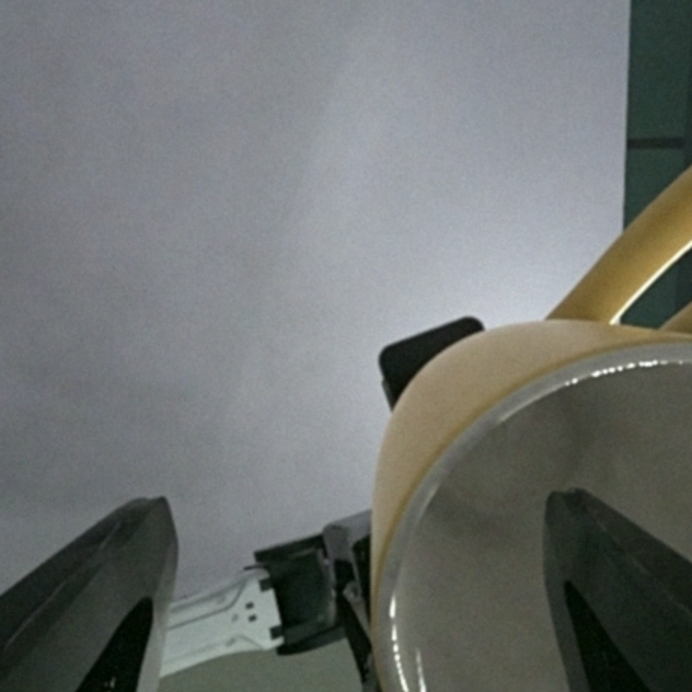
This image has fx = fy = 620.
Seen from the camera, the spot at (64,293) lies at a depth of 65.7 centimeters.
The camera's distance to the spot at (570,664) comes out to 8.6 centimeters.
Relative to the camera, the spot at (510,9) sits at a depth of 70.6 centimeters.
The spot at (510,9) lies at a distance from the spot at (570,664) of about 76.3 centimeters.
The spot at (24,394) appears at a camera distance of 67.6 centimeters.
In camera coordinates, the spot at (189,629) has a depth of 46.3 centimeters.
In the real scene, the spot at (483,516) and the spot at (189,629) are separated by 36.5 centimeters, point to point.
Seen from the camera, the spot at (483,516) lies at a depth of 18.1 centimeters.
